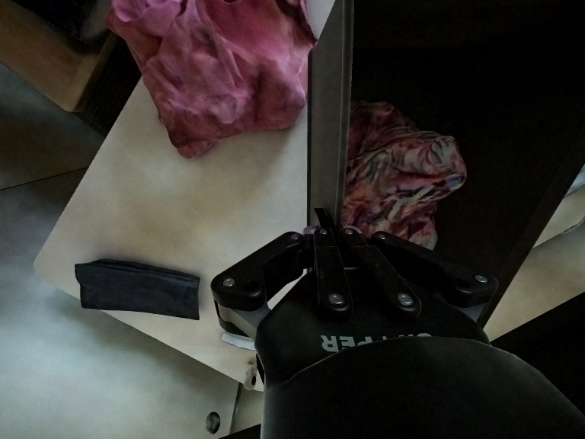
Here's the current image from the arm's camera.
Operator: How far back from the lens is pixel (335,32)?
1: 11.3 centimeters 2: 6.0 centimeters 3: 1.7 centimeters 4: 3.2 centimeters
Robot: 1
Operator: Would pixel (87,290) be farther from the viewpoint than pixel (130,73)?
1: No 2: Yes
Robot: 1
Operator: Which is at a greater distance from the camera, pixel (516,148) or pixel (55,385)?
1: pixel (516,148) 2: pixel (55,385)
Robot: 2
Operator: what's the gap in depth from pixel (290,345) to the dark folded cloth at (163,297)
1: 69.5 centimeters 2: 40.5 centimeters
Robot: 2
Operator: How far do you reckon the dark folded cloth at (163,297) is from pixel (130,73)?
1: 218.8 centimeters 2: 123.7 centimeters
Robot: 2
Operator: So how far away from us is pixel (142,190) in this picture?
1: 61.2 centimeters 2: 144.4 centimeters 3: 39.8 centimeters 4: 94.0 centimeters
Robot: 3
